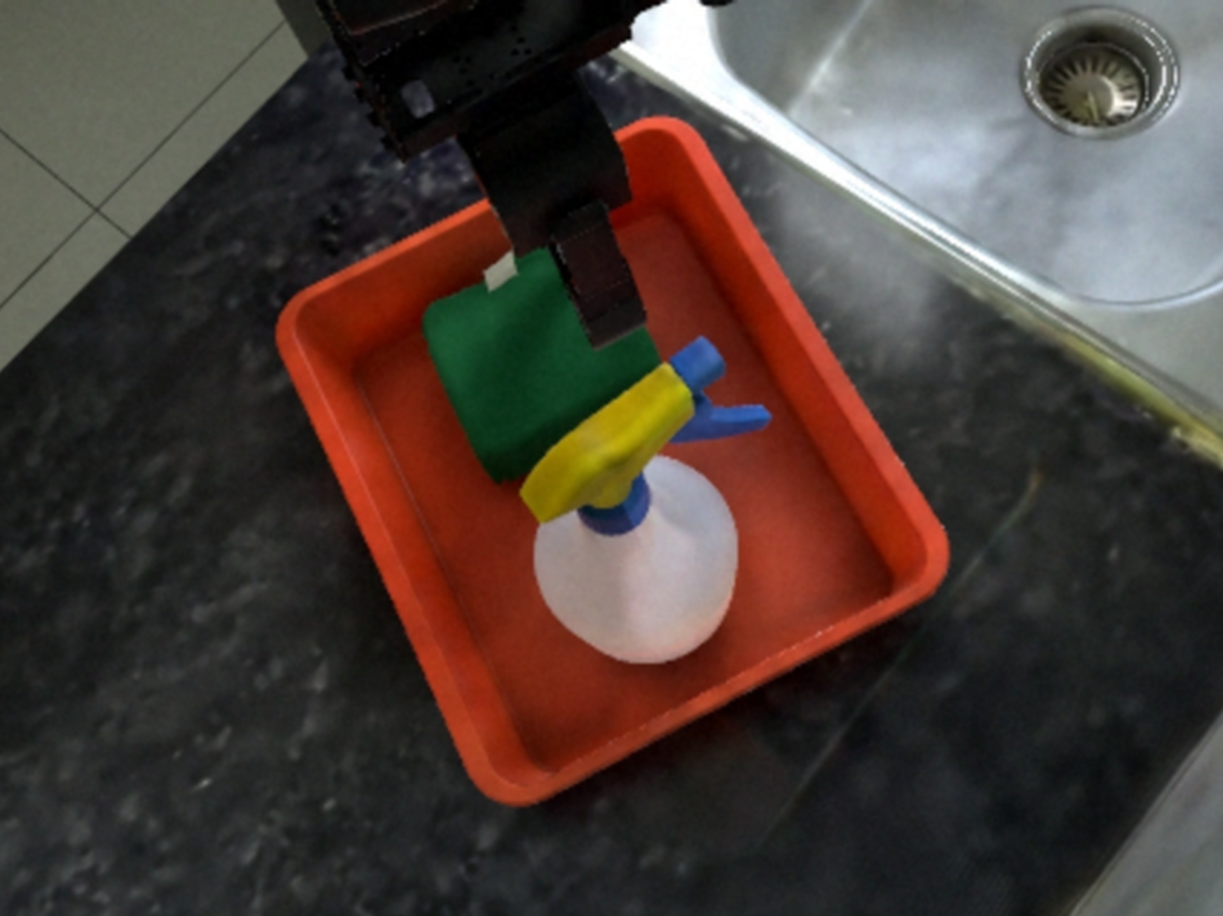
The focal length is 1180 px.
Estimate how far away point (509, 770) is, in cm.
54.9
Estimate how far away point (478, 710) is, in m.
0.555
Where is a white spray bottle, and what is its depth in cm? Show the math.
Location: (676, 590)
Edge pixels: (559, 620), (731, 519)
Span in pixels = √((731 - 559)² + (620 - 519)²) = 199 px
Real span ≈ 9.3 cm
Distance from the camera = focal length · real span / span in pixels = 1180 · 9.3 / 199 = 55.1 cm
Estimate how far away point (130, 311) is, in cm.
69.3
